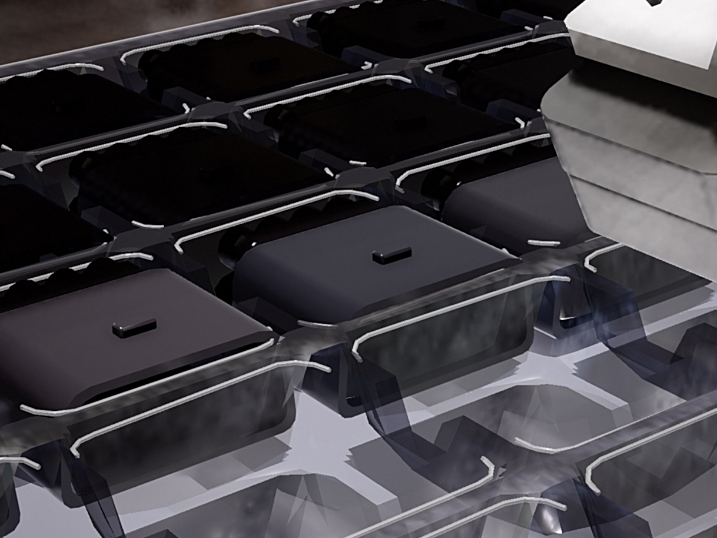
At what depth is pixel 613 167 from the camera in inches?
10.16

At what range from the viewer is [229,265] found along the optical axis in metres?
0.395

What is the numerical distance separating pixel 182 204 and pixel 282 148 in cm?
5.8

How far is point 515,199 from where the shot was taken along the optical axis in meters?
0.405

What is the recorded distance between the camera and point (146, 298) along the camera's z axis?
360mm

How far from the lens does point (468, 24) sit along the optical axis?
0.535 m

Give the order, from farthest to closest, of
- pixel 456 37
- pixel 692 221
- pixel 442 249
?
pixel 456 37 → pixel 442 249 → pixel 692 221

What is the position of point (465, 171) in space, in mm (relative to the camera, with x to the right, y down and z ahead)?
(25, -23, 423)

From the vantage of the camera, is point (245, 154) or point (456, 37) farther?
point (456, 37)

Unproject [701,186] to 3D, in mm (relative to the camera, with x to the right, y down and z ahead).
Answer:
(46, -11, 243)

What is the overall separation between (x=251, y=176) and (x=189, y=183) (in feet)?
0.047

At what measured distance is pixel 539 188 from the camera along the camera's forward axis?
1.348 feet

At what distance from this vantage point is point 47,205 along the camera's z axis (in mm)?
407

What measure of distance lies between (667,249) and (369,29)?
281 millimetres

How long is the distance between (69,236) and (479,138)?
112mm

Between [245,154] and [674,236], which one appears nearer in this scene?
[674,236]

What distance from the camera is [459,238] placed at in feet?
1.261

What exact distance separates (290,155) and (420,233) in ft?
0.254

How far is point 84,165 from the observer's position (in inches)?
17.19

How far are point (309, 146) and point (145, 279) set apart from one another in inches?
3.66

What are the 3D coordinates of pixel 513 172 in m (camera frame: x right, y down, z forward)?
(0.036, -0.022, 0.420)

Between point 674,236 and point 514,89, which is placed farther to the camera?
point 514,89

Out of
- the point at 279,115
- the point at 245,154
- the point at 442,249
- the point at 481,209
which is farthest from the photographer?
the point at 279,115
